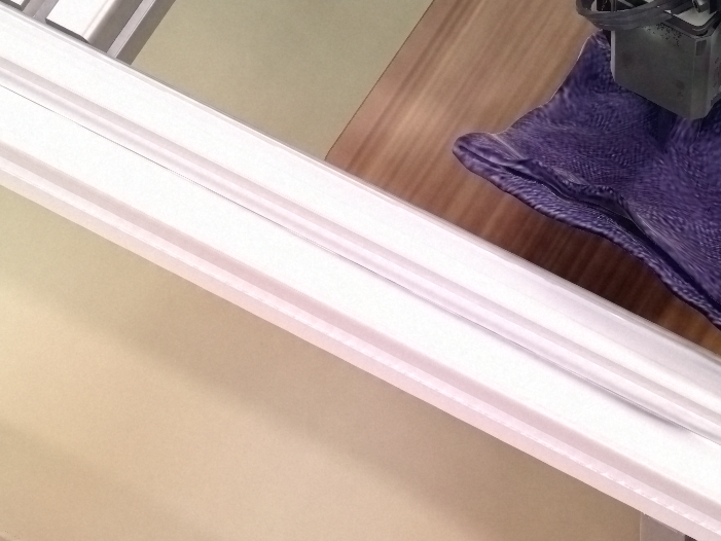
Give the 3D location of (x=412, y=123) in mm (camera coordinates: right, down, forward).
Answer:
(16, -44, 954)

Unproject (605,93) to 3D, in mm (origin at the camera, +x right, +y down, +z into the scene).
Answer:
(71, -51, 929)

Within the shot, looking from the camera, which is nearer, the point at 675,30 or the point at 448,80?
the point at 675,30

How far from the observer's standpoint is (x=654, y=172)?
0.895 m

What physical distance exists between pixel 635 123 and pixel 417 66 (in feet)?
0.270

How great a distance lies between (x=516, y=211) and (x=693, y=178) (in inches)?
2.59

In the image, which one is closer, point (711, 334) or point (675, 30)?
point (675, 30)

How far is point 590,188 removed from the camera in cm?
87.2

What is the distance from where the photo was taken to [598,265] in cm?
93.1

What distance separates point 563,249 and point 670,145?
0.055 metres

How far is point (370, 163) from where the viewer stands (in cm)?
95.0

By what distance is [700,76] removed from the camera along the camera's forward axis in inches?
32.14

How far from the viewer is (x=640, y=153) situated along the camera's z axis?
901mm

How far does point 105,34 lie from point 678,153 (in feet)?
0.570

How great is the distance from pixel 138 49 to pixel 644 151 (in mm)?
166

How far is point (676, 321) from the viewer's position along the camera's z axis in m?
0.922

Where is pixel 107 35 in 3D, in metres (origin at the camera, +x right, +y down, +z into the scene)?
(-0.074, -0.069, 0.943)

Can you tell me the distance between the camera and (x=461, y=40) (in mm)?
965

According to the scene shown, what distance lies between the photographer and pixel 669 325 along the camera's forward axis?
36.27 inches

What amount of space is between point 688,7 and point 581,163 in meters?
0.114
